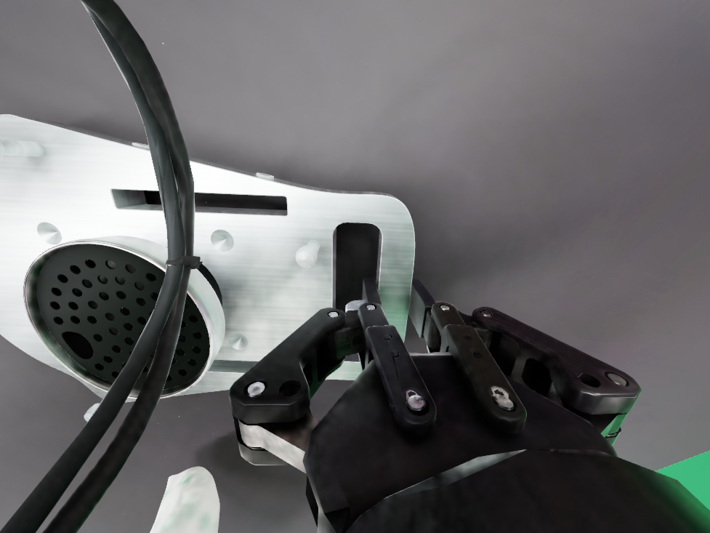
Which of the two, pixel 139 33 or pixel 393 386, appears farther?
pixel 139 33

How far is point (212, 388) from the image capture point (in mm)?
186

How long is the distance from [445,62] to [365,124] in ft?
0.190

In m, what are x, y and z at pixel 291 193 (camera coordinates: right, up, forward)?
(-0.034, 0.039, 0.136)

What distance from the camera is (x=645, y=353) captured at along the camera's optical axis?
237 millimetres

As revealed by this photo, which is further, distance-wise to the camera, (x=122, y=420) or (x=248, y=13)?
(x=122, y=420)

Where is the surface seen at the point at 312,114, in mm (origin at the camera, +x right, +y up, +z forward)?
(-26, 95, 157)

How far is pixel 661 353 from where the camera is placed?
0.238 meters

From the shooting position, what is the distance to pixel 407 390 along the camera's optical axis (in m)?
0.072

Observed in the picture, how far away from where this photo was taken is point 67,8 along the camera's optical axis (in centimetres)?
13.6

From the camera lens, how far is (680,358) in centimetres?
24.1

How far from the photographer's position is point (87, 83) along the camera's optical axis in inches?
5.79

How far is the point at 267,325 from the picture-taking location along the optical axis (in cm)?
16.6

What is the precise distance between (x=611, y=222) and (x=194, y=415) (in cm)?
38.7

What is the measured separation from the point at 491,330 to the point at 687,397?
335 millimetres

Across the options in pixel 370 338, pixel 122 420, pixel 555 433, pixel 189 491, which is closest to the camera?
pixel 555 433

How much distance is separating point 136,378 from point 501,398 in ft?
0.344

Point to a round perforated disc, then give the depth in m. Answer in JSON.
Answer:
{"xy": [64, 261], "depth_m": 0.117}

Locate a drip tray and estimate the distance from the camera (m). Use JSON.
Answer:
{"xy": [134, 244], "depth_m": 0.115}
